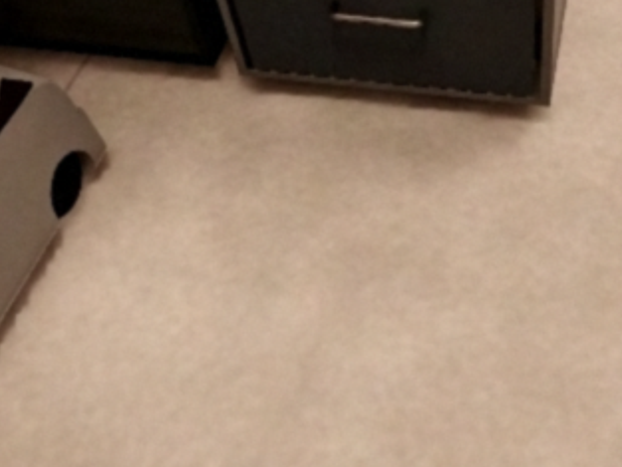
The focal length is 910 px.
* **the spot at pixel (x=16, y=104) depth from viewpoint:** 5 feet
* **the spot at pixel (x=0, y=78) depth (from camera):** 5 feet
* **the spot at pixel (x=146, y=54) observed depth:** 6 feet
